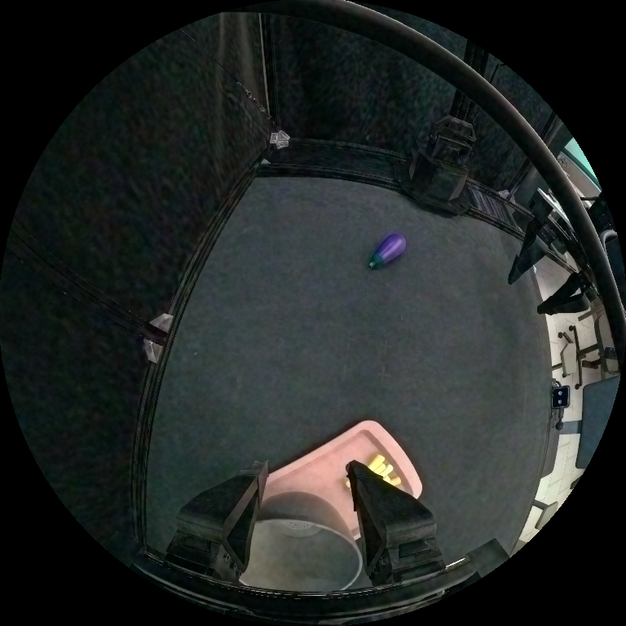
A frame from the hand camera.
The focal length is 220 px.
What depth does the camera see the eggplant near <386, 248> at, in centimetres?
30.8 centimetres
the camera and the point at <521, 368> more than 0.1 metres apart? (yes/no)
yes
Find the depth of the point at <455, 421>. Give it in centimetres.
23.6 centimetres
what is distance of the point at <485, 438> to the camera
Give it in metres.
0.221 metres
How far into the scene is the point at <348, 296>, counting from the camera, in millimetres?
309 millimetres
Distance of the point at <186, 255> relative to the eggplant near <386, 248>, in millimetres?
332 millimetres
